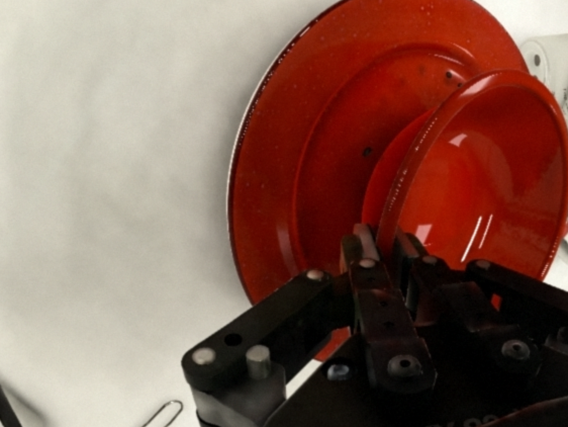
viewer distance to the point at x=304, y=176 (centimetres) = 20
line length the point at x=6, y=232 to the point at x=304, y=176 (centimetres) = 17
the point at x=257, y=331 depth (centimetres) = 9
